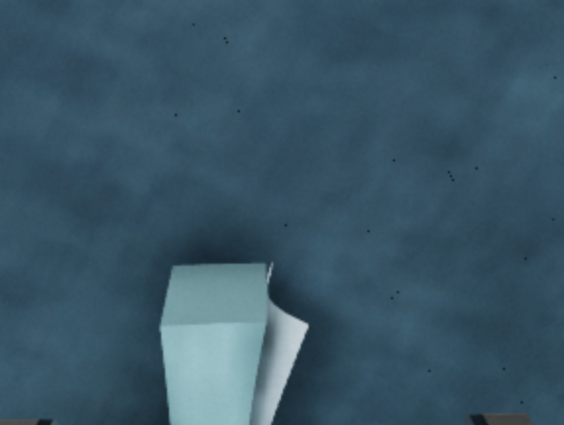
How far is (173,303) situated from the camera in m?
0.175

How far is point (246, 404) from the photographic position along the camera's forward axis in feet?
0.569

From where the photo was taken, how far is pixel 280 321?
0.174 meters

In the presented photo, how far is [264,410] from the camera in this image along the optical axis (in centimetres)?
17.7
